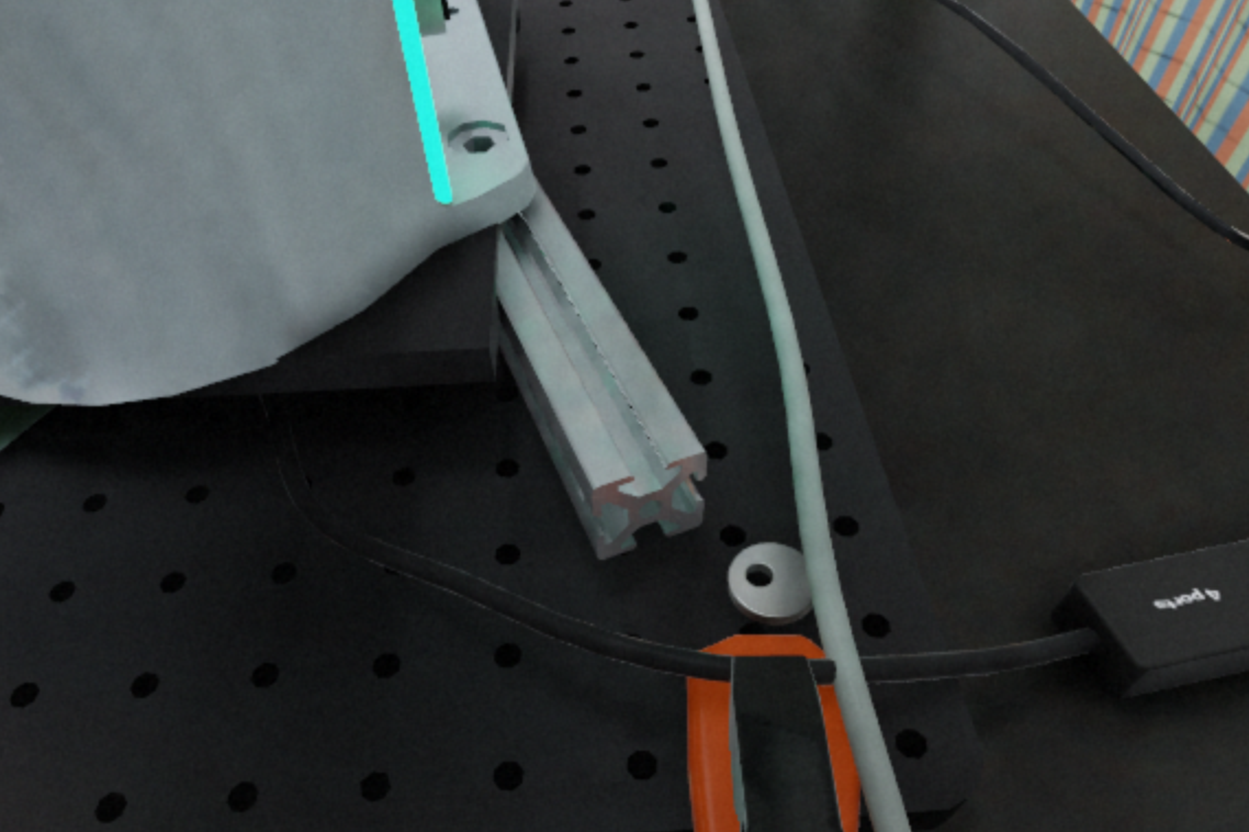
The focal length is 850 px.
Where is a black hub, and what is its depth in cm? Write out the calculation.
Pixel: (1149, 628)
Endpoints: (1166, 558), (1192, 682)
Apparent span = √((1192 − 1166)² + (682 − 558)²) = 127 px
Physical span ≈ 2.6 cm
Depth = focal length × physical span ÷ apparent span = 850 × 2.6 ÷ 127 = 17.4 cm
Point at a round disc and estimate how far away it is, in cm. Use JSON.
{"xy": [789, 574], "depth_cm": 18.0}
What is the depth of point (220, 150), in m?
0.164
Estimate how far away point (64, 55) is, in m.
0.144
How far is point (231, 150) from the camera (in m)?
0.166
